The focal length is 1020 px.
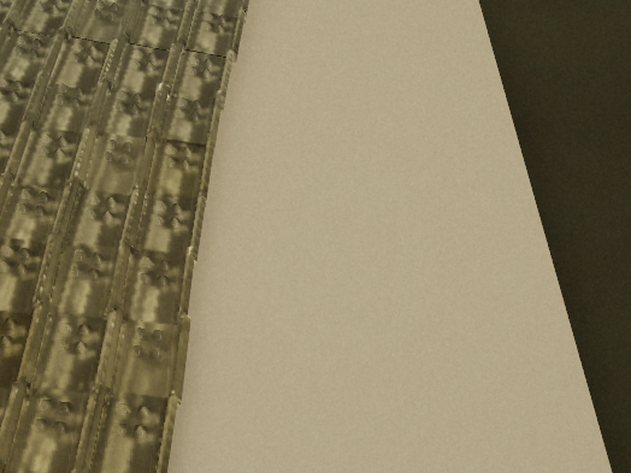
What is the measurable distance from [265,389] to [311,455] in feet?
0.049

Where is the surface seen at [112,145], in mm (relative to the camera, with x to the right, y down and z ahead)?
(-43, -19, 213)

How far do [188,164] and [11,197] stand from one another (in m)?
0.037

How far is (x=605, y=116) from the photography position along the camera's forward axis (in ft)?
0.969

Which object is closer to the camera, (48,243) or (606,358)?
(48,243)

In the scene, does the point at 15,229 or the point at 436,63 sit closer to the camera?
the point at 15,229

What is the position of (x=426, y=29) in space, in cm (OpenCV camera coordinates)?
(2.9, -5.4, 26.4)

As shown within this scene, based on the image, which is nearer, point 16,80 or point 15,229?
point 15,229

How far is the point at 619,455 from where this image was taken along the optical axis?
0.220 m

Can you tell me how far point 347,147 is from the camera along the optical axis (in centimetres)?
23.0

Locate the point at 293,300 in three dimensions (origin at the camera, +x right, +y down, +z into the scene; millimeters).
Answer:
(-4, 12, 199)

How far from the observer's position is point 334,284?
0.666ft

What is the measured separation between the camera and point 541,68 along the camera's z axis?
12.00 inches

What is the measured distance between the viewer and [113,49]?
9.07 inches

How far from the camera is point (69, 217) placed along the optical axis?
0.197 m

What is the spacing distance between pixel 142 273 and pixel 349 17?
10.2cm

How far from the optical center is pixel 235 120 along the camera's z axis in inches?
8.99

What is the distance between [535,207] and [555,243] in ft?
0.108

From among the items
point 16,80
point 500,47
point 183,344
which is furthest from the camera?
point 500,47

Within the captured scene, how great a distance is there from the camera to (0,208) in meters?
0.195

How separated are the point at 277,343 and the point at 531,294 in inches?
2.19

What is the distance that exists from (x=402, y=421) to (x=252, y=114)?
0.267 feet

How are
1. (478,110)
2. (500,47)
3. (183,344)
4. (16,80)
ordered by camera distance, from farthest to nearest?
(500,47) > (478,110) > (16,80) > (183,344)
